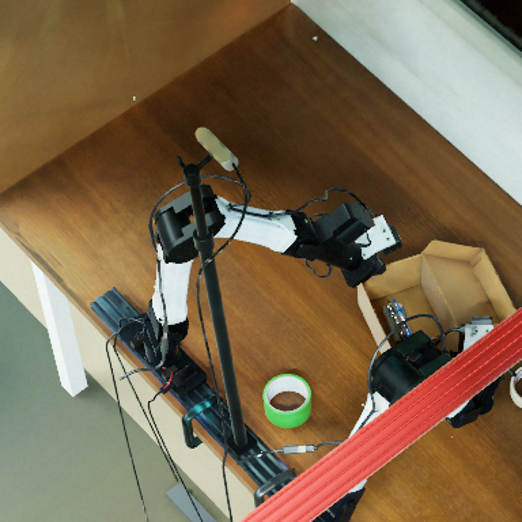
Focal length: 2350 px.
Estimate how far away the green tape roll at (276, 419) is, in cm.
443.9
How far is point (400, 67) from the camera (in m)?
4.79
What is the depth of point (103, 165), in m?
4.84
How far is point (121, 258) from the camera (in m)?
4.70
